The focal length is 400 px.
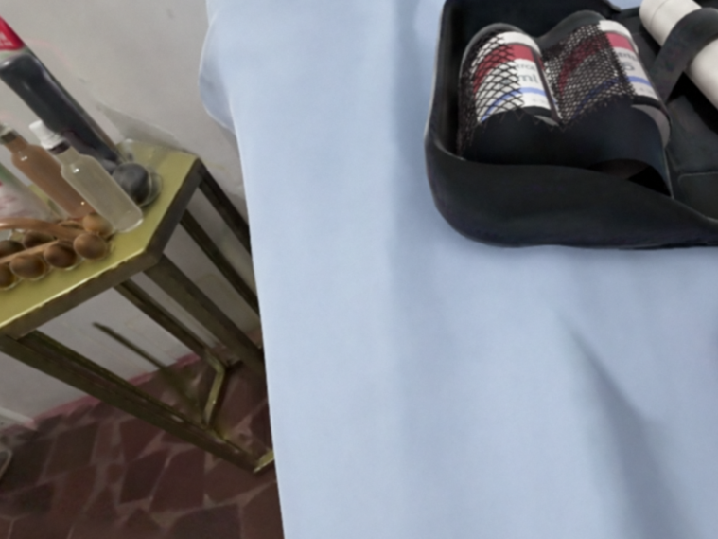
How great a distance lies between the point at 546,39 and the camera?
13.9 centimetres

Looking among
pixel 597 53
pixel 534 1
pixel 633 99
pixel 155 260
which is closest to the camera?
pixel 633 99

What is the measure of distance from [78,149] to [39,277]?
0.551ft

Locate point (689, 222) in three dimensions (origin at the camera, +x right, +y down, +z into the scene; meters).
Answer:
(0.087, -0.012, 0.092)

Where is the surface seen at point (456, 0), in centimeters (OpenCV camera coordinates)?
(4.7, -11.7, 18.7)

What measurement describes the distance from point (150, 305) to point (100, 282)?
409 millimetres

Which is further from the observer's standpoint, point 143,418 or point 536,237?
point 143,418

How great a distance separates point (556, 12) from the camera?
0.190m

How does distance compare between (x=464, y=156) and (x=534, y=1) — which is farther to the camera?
(x=534, y=1)

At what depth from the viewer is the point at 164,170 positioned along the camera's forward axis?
663 mm

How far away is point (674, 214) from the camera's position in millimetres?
92

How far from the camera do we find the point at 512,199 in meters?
0.103

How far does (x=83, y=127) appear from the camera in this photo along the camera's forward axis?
23.64 inches

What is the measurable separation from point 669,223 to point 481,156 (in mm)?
53

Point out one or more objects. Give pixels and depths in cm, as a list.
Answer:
- wooden roller massager (16, 261): 54.6 cm
- hexagonal stand (174, 170): 65.4 cm
- translucent bottle (94, 181): 54.3 cm

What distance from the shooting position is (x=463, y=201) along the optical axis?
0.369 ft

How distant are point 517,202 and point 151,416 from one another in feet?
2.323

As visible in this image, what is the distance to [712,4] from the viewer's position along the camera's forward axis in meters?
0.166
